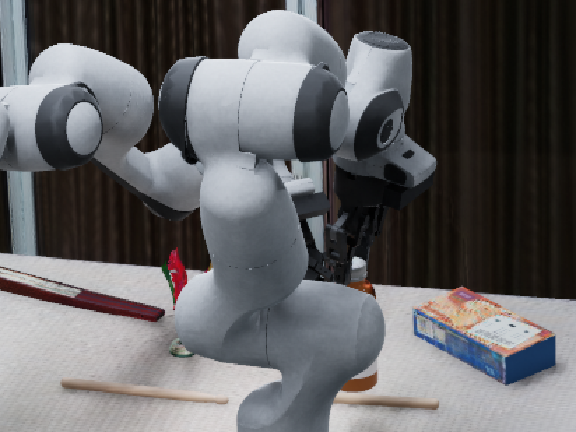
**Question:** Relative to the camera, is pixel column 323, row 92 farther off than the dark red folded fan at column 4, row 276? Reply YES or NO.
**Answer:** NO

**Question:** I need the actual distance from the dark red folded fan at column 4, row 276 to the wooden drumstick at column 399, row 403, not the on-screen one.
**Answer:** 0.68 m

**Question:** Is pixel column 91, row 6 in front of pixel column 278, row 189, as seen from the camera? Reply YES or NO.
**Answer:** NO

**Question:** What is the depth value of the wooden drumstick at column 399, row 403?
**Answer:** 4.57 m

**Question:** For the log: distance between pixel column 3, row 372 and pixel column 91, row 6?
**Answer:** 0.62 m

**Question:** the depth at pixel column 515, row 214?
**Answer:** 5.05 m

**Question:** Pixel column 537, row 400 to pixel column 515, row 214, how far?
**Answer:** 0.53 m

**Question:** I'd like to know the distance between pixel column 323, row 92 and pixel column 575, row 77.
**Answer:** 1.21 m

